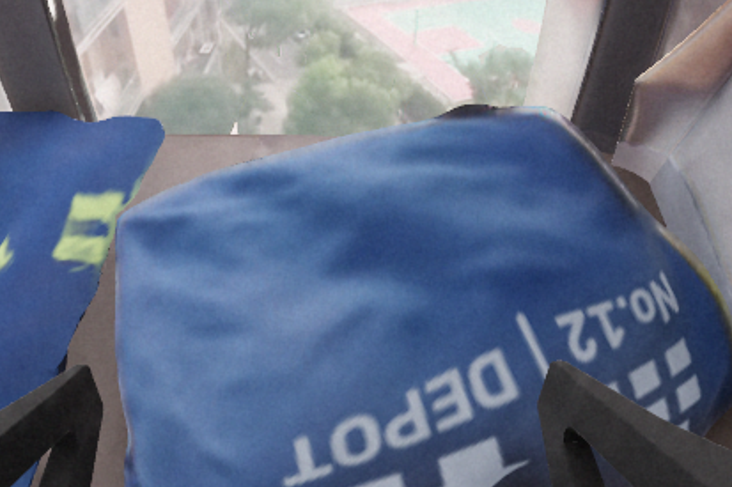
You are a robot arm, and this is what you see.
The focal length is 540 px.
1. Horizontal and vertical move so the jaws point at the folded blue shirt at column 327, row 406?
right 0.3 cm, then down 8.9 cm
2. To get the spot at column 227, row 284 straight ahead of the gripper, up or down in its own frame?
down
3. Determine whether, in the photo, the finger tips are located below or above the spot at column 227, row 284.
below
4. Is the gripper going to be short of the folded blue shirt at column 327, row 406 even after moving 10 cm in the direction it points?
no
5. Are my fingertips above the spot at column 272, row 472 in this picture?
yes
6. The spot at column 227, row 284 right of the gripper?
no
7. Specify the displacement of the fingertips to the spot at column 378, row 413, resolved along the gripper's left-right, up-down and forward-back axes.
right 2.5 cm, then down 9.0 cm, then forward 7.6 cm
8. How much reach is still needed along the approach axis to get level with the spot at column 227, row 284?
15.0 cm
